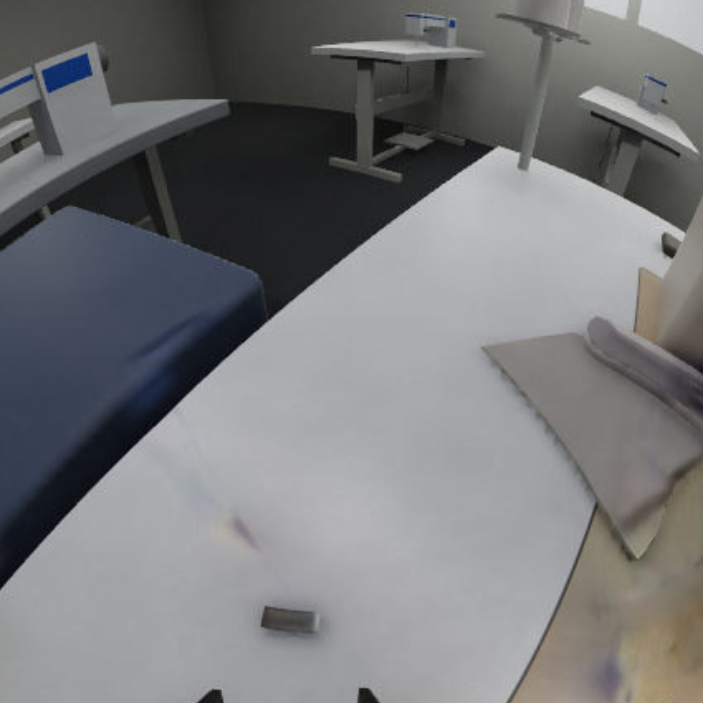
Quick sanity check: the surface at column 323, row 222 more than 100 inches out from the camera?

no

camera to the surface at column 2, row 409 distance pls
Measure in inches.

10.2 inches from the camera.

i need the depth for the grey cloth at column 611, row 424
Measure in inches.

Looks like 8.8 inches.

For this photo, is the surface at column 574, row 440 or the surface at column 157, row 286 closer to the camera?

The surface at column 574, row 440 is closer.

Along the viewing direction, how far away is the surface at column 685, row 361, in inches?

Roughly 10.0 inches from the viewpoint.

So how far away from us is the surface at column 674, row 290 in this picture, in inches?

That's 11.3 inches.

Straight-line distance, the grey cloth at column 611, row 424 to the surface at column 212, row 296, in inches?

Close to 12.9 inches.

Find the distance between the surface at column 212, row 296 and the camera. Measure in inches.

Roughly 13.8 inches.

